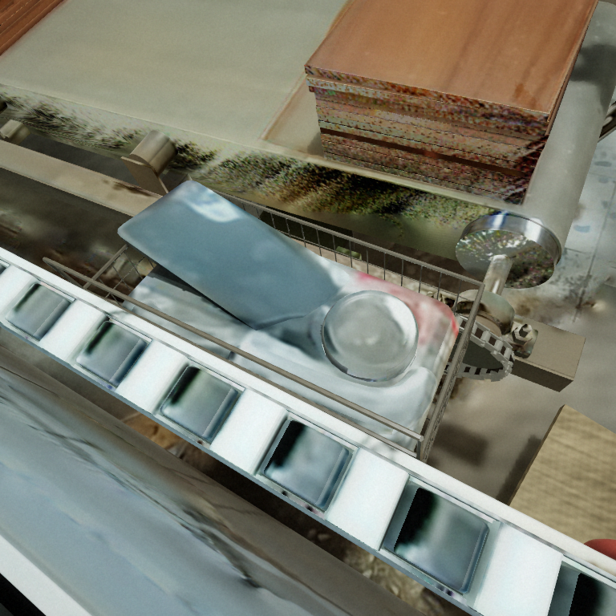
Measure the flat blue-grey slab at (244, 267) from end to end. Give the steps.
Physical size ≈ 15.5 cm
Edge pixels: (146, 207), (314, 309)
Size in the image = √((314 − 146)² + (309 − 207)²) = 197 px
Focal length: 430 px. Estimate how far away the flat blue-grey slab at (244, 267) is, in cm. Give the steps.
Depth = focal length × physical size / size in the image = 430 × 15.5 / 197 = 33.8 cm
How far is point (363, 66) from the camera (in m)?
0.406
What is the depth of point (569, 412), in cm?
73.9
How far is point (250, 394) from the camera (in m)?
0.169
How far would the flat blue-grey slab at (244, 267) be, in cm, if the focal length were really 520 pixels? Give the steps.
Depth = focal length × physical size / size in the image = 520 × 15.5 / 197 = 40.9 cm
